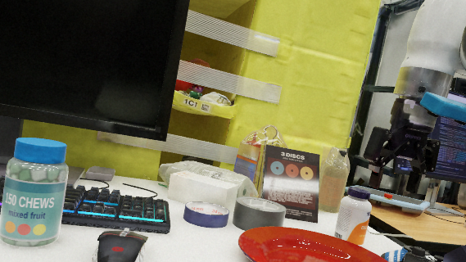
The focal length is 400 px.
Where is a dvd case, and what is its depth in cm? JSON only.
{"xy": [289, 175], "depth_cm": 93.9}
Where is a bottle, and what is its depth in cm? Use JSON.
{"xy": [30, 191], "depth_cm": 49.5}
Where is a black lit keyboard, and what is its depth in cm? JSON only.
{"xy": [100, 212], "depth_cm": 62.9}
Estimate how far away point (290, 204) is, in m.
0.914
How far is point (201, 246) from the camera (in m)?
0.635
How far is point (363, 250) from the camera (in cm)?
71.2
